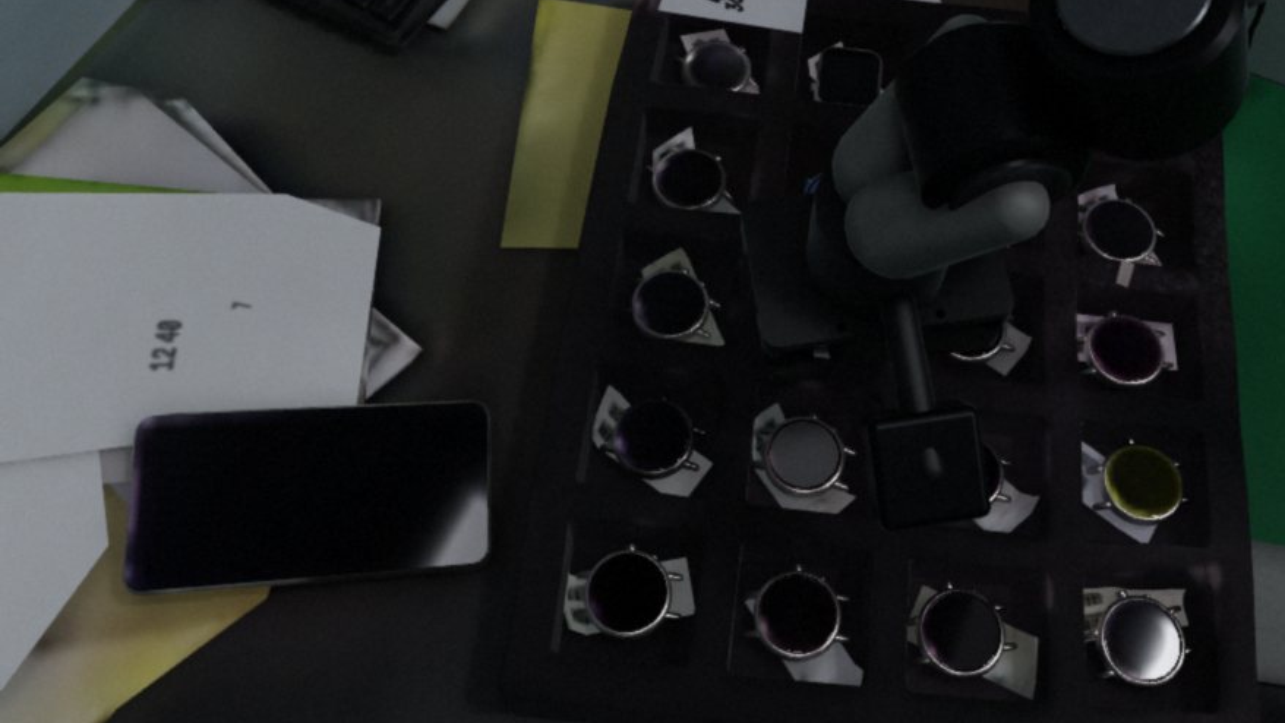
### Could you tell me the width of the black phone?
8.2 cm

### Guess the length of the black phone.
16.5 cm

